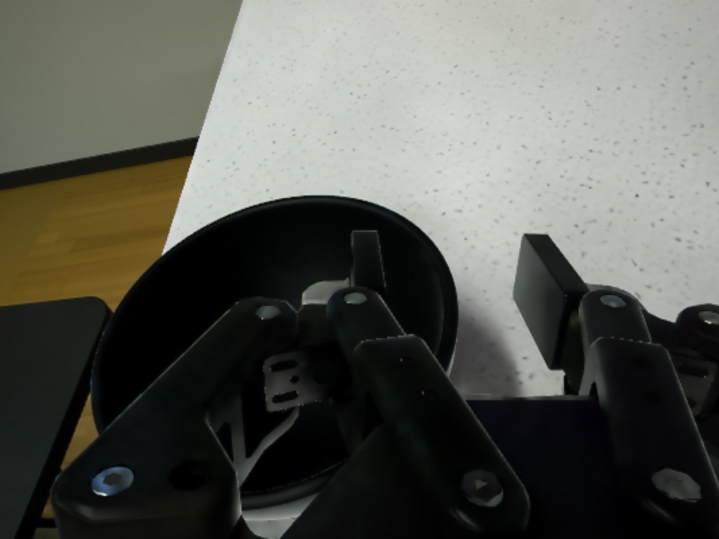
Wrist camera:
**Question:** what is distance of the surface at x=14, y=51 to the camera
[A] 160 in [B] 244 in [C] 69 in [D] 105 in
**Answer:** C

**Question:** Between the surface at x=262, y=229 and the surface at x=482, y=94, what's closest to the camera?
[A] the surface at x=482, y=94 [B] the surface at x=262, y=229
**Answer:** B

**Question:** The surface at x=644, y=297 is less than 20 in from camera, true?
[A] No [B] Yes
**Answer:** B

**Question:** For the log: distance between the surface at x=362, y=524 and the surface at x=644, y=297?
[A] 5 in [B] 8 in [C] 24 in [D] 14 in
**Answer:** B

